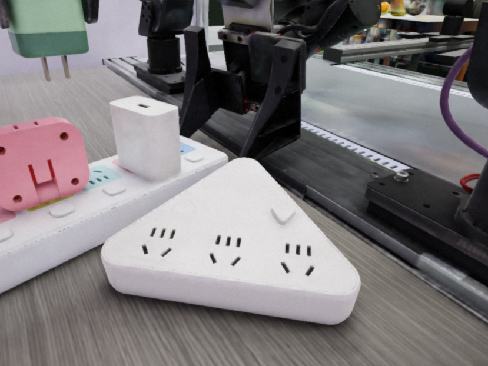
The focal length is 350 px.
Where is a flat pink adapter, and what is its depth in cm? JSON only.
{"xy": [55, 157], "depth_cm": 24.3}
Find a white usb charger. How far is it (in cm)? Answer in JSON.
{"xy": [143, 133], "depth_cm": 26.4}
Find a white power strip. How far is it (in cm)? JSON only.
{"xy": [239, 218], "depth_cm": 22.4}
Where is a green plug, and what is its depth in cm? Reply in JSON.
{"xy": [33, 13], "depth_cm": 19.4}
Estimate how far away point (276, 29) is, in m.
0.378
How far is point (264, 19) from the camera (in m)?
0.332
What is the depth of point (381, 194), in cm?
28.0
